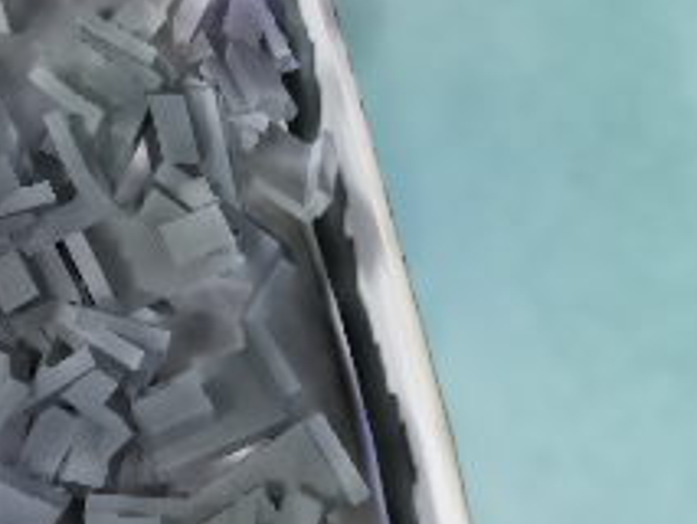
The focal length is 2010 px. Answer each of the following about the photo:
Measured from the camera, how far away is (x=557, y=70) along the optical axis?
1.022ft

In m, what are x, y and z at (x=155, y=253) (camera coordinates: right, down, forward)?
(-0.023, -0.001, 0.239)

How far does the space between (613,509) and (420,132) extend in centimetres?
6.2

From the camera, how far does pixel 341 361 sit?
24.5 centimetres

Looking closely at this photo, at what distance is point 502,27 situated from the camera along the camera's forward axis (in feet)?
1.028

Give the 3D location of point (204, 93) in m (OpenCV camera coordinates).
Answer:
(-0.017, -0.020, 0.242)

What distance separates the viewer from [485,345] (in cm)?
29.6

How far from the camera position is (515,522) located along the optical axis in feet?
0.942

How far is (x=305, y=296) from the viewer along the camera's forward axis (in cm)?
24.6

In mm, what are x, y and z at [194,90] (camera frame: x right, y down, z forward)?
(-18, -21, 242)

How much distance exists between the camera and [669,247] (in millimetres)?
303

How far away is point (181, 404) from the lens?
23.0cm

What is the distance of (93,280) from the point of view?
23.4 cm
